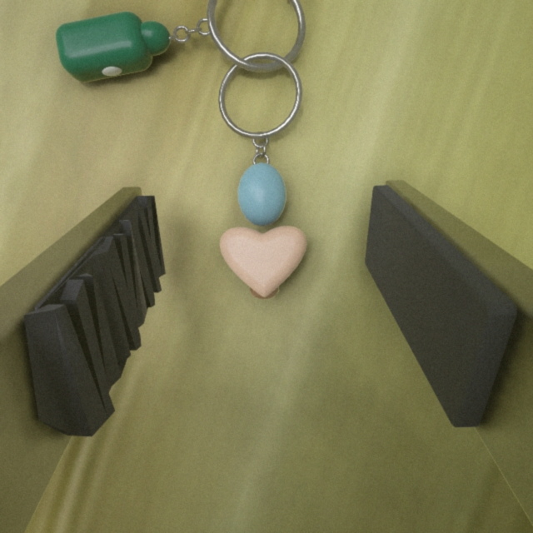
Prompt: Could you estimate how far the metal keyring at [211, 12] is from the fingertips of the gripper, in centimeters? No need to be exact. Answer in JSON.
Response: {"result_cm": 6}

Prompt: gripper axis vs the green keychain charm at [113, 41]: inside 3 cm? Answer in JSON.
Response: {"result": false}

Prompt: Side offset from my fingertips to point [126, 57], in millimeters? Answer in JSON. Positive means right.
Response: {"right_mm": -34}

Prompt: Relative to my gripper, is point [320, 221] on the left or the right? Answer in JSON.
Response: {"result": "right"}

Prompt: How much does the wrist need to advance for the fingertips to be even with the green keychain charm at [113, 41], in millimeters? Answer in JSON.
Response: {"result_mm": 32}

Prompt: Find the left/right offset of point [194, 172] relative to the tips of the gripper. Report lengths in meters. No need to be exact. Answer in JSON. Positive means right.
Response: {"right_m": -0.02}

